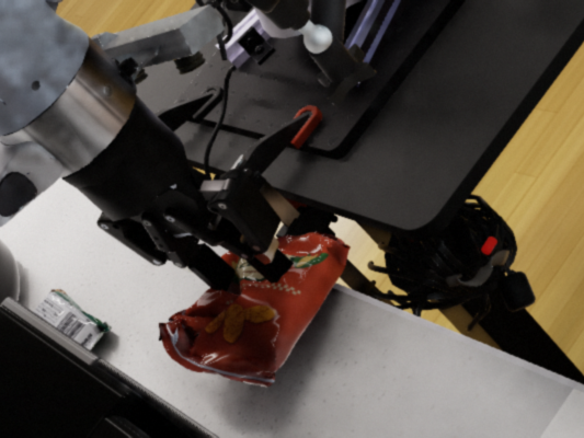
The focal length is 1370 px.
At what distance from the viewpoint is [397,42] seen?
1.229 m

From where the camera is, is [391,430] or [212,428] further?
[212,428]

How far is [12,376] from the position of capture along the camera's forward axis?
51.0cm

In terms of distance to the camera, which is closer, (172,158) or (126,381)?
(126,381)

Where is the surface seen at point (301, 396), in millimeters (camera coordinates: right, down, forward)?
(7, 122, 935)

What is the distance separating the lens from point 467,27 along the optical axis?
1.197 metres

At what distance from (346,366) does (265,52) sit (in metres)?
0.518

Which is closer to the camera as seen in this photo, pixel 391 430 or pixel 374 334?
pixel 391 430

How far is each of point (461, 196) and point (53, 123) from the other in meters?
0.360

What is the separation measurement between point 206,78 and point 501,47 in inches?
15.03

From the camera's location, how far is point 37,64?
2.713 ft

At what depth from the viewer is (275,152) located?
120.9cm

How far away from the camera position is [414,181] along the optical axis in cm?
110.1

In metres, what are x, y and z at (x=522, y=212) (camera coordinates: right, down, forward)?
(0.384, -0.010, 2.276)

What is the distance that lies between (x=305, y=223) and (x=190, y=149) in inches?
7.70

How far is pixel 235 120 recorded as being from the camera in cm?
132.4

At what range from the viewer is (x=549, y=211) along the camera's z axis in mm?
2235

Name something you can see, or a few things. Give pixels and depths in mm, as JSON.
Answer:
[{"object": "red chip bag", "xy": [253, 327], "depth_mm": 945}]
